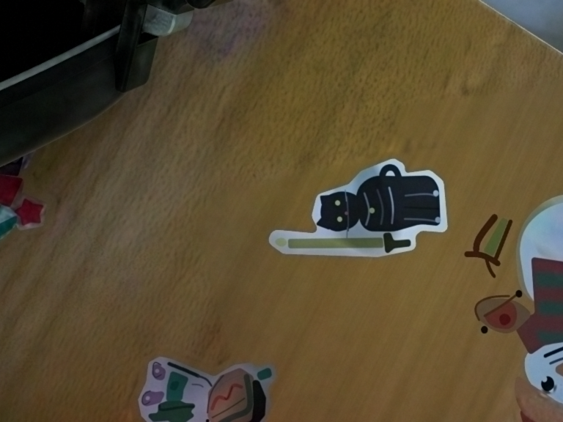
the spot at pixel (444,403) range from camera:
36.1 cm
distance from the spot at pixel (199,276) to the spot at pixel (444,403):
14.1 cm
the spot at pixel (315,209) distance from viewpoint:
35.6 cm
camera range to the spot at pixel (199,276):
34.0 cm
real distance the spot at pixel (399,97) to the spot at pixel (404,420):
16.6 cm
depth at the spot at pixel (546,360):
37.7 cm
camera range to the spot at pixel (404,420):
35.6 cm
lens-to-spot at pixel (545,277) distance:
38.1 cm
